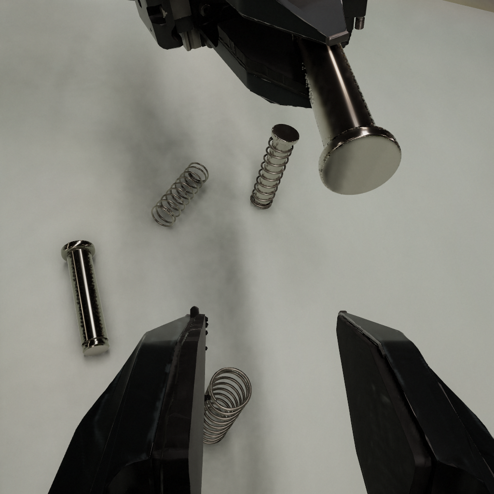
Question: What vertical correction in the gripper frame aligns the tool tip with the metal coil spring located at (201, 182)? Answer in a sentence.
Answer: The gripper should go 1.0 centimeters down.

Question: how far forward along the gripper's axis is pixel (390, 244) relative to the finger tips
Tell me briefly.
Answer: Roughly 17.4 centimeters ahead of the tips.

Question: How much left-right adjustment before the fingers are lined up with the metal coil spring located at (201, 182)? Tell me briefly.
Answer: Looks like 3.2 centimeters left.

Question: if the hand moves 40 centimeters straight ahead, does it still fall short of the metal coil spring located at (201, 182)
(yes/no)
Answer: no

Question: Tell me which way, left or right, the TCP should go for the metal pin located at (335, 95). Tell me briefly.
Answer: From what I can see, right.

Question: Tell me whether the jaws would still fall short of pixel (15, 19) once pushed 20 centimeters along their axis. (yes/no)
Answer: yes

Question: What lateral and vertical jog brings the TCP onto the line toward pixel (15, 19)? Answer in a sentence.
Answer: Correction is 20.3 centimeters left and 9.6 centimeters up.

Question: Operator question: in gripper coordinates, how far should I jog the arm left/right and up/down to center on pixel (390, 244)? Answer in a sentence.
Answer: It's 9.8 centimeters right and 5.6 centimeters down.

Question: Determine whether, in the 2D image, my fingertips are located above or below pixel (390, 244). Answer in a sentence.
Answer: The fingertips appear below pixel (390, 244) in the 2D image.

